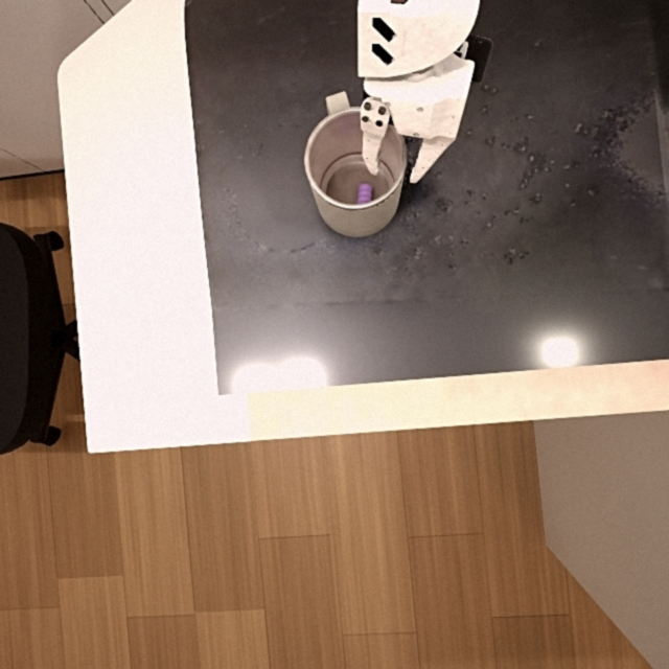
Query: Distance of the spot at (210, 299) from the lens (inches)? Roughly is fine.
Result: 18 in
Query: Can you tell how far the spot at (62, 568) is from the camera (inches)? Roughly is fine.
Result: 49 in
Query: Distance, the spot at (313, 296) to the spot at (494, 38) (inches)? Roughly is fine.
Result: 13 in
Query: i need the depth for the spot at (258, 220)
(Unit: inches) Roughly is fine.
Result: 18 in
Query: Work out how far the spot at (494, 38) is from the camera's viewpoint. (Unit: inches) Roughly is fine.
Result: 17 in
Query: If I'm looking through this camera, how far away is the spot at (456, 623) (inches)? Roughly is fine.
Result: 45 in
